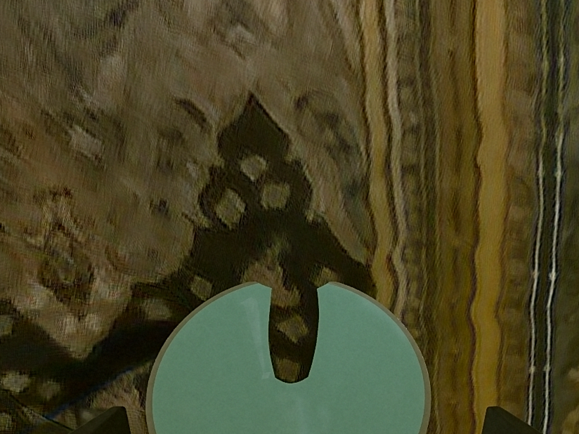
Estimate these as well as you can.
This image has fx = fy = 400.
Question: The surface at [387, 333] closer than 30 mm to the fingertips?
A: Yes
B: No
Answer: B

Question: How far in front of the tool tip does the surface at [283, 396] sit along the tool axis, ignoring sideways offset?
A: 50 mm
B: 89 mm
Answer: A

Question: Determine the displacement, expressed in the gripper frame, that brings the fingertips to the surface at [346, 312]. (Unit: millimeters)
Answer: 15 mm right, 1 mm up and 52 mm forward

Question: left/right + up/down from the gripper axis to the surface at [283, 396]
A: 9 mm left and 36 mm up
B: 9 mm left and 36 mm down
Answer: B

